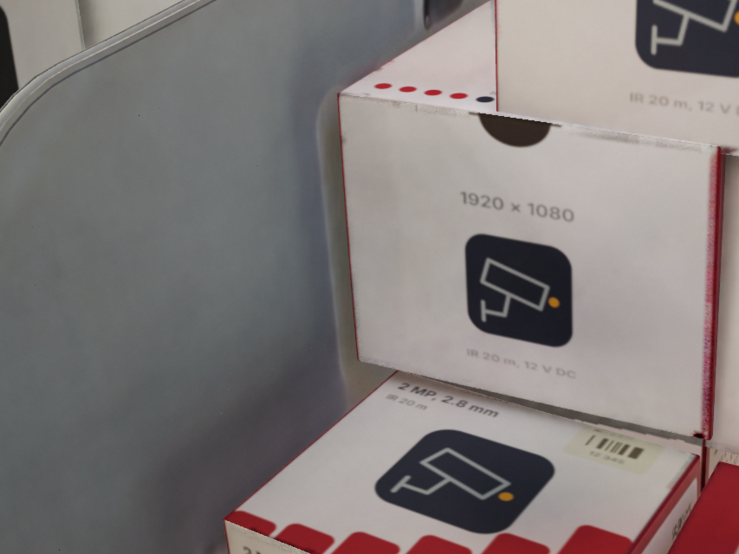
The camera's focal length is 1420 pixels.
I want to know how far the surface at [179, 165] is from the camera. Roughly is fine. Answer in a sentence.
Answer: It's 37 cm away.
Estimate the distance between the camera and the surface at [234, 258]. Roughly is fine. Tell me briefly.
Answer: 39 cm from the camera.
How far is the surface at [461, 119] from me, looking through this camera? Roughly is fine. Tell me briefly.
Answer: Around 39 cm.
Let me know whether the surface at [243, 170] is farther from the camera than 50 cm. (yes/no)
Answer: No.
